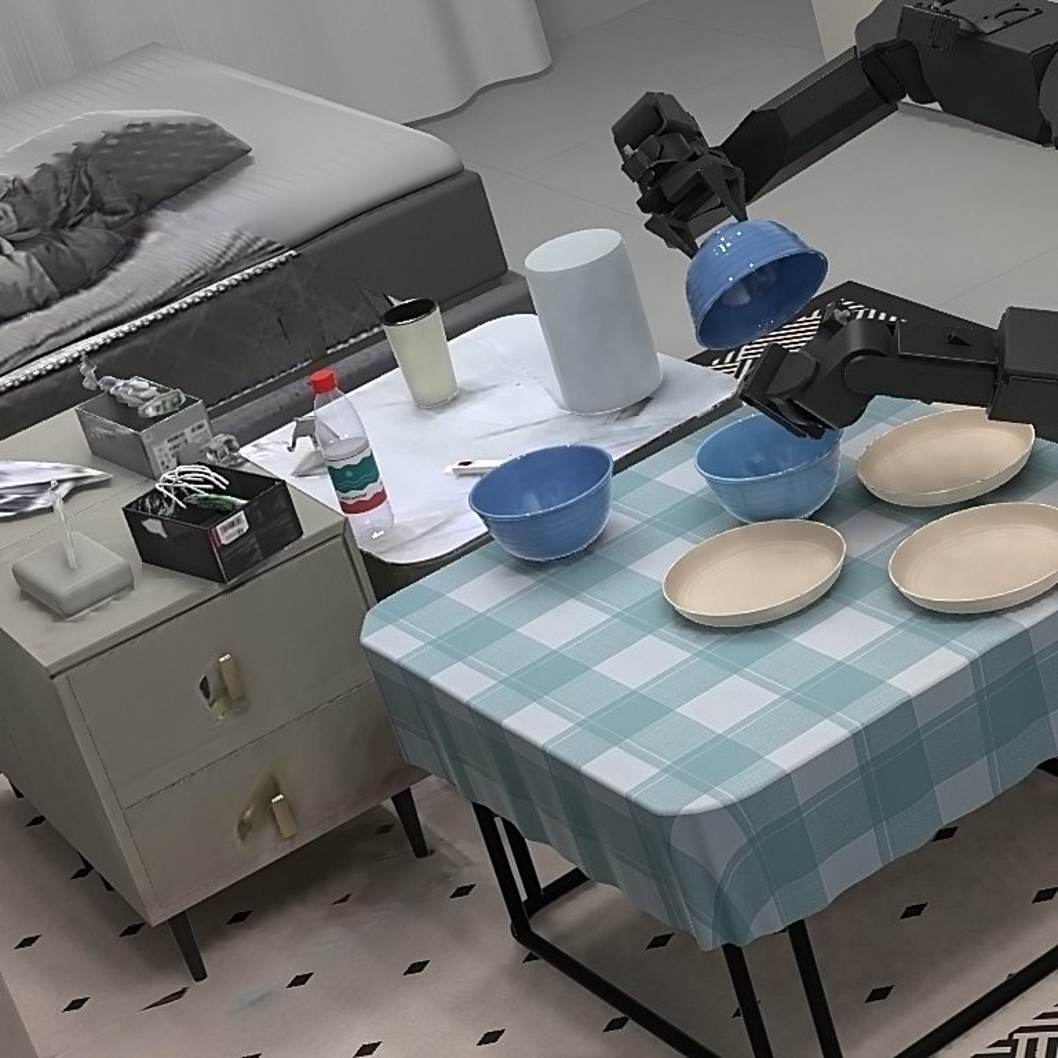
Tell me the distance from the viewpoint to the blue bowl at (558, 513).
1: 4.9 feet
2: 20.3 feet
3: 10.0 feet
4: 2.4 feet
3
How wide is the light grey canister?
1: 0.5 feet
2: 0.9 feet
1
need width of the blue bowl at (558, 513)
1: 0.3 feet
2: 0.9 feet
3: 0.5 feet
3
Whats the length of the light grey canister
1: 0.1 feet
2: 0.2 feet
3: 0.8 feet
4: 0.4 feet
3
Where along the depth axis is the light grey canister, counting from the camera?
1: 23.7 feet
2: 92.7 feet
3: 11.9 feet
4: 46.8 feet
3
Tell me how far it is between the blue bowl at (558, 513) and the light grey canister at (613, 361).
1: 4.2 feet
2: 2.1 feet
2
